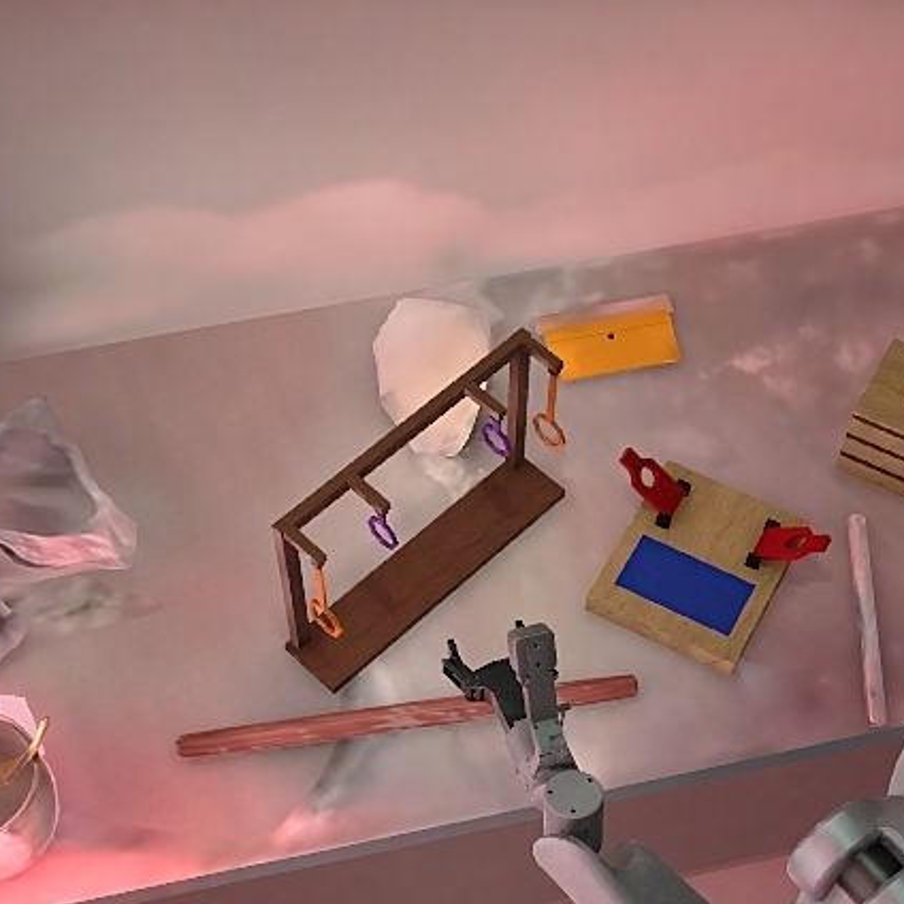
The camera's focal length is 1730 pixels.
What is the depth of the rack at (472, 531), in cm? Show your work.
True span ≈ 42.3 cm
Edges: (287, 622), (556, 392)
Apparent span = √((556 − 287)² + (622 − 392)²) = 354 px
Depth = focal length × true span / apparent span = 1730 × 42.3 / 354 = 206.7 cm
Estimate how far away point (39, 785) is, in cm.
191.0
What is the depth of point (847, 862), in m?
1.543
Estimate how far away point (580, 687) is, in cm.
207.0
